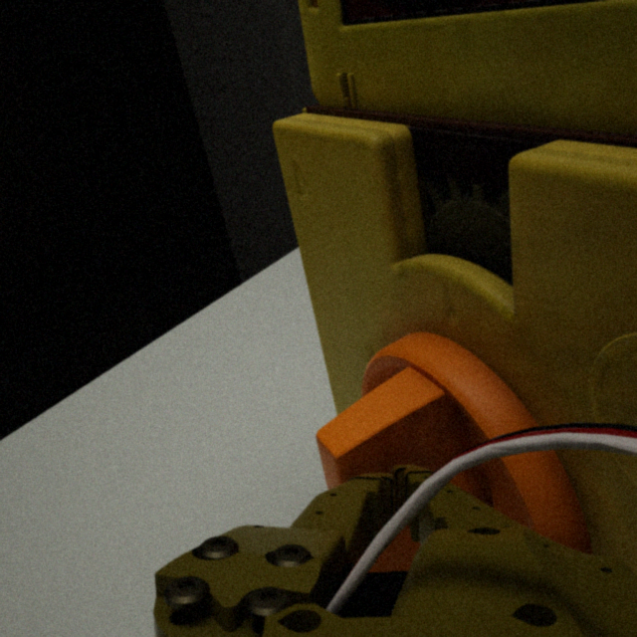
<question>Of the spot at <76, 575> and the spot at <294, 582>, which lies nearer to the camera?</question>
<answer>spot at <294, 582></answer>
<question>Of the spot at <335, 140> and the spot at <271, 446>, which lies nearer to the camera?</question>
<answer>spot at <335, 140></answer>
<question>Of the spot at <589, 303> and the spot at <266, 564>, which lies nearer to the camera?</question>
<answer>spot at <266, 564></answer>
<question>The spot at <319, 186> — depth in centimeters? Roughly is fine. Just the number.</question>
<answer>21</answer>
<question>Say how far the spot at <335, 140> is from the spot at <294, 582>. I need it in centimeters. Roughly is fine. Just the number.</question>
<answer>14</answer>
